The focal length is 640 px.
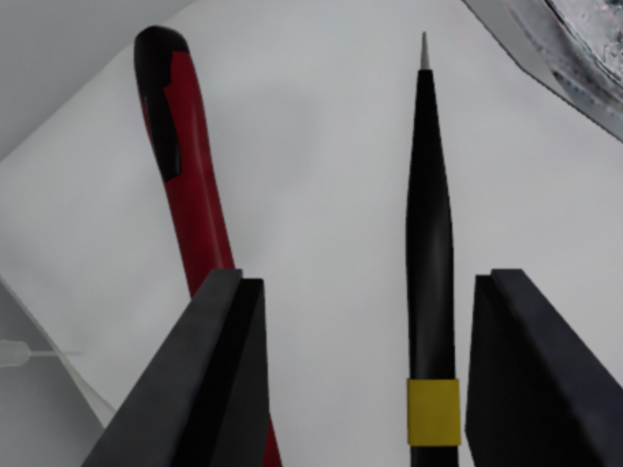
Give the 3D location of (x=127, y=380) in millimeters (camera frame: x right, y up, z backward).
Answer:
(-44, -35, -157)

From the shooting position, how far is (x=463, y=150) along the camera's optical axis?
161 mm

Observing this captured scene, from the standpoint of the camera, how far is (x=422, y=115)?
15.8 cm

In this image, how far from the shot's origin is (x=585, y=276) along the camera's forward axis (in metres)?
0.154

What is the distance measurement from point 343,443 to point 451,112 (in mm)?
86

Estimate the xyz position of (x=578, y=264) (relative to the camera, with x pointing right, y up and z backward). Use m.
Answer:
(0.066, -0.008, -0.155)

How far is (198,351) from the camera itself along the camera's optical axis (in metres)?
0.066

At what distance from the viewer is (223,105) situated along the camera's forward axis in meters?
0.166

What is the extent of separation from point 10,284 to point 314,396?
8.0cm

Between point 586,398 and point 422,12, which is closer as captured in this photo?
point 586,398

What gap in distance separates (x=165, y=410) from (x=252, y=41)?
13.0 cm

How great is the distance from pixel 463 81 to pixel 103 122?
0.094 metres

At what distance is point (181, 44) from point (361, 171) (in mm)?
55

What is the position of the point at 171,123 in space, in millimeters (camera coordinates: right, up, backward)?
(-34, 27, -155)

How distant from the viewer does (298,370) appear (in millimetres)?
155

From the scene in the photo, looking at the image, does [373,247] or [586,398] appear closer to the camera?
[586,398]

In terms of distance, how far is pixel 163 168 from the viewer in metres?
0.156

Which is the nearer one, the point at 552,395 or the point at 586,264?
the point at 552,395

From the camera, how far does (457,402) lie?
14.7 cm

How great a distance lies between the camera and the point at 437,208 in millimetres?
154

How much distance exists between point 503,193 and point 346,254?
0.042m
